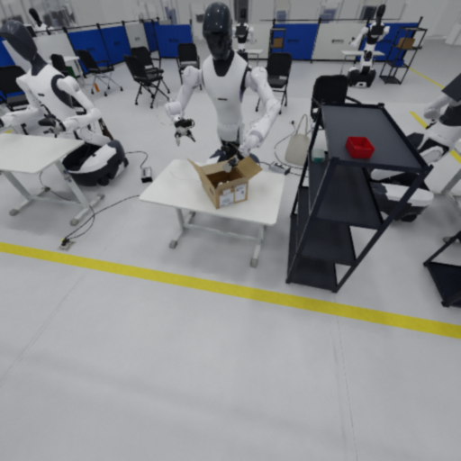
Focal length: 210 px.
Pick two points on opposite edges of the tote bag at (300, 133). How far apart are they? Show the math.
Actual size ≈ 61.3 cm
Opposite edges: (293, 163), (306, 114)
Apparent size = √((306 - 293)² + (163 - 114)²) = 51 px
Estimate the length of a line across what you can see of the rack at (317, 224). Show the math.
Actual size ≈ 128.4 cm
Opposite edges: (334, 292), (384, 107)
Apparent size = √((384 - 334)² + (292 - 107)²) = 192 px
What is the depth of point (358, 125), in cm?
121.3
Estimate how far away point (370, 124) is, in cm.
122.0
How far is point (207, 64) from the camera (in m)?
1.437
